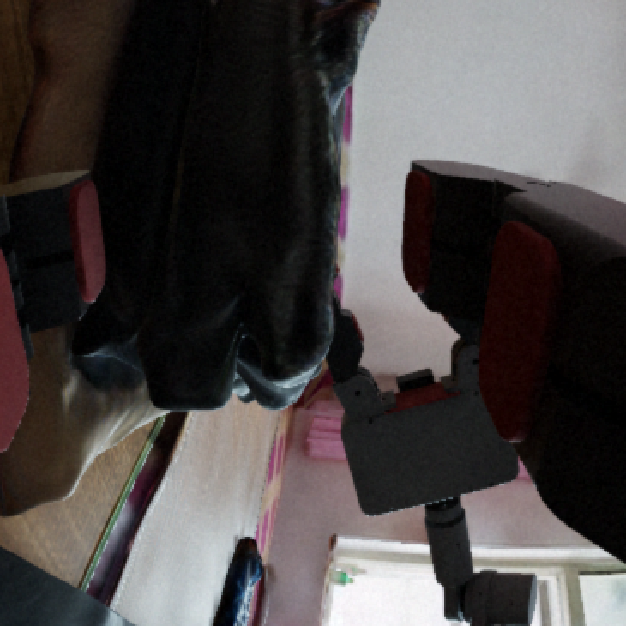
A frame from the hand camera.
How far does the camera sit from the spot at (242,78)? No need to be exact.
19 cm.
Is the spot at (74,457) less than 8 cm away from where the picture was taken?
Nope.
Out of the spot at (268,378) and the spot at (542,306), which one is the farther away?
The spot at (268,378).
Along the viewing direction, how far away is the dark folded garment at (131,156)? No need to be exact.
19 cm.
